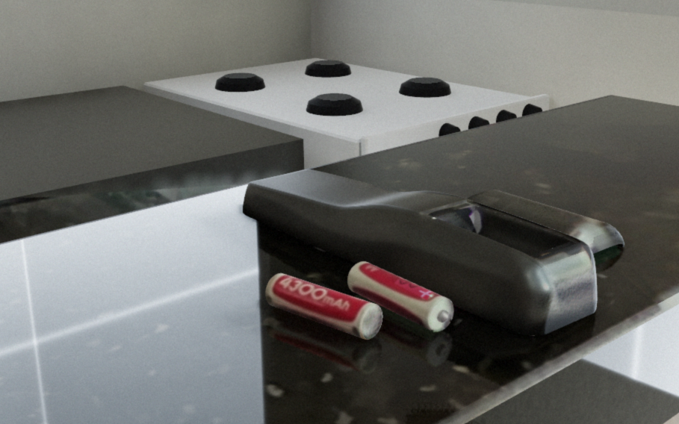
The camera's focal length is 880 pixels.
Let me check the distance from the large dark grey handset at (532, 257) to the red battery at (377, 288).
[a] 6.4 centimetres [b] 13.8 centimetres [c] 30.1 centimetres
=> a
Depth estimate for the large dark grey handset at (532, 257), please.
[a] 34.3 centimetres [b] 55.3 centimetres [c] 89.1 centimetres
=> a
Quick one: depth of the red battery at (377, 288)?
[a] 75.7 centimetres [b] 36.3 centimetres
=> b
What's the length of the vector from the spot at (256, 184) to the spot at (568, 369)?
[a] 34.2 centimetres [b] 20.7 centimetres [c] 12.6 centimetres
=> b
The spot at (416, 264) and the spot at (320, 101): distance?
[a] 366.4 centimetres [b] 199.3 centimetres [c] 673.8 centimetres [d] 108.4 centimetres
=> d
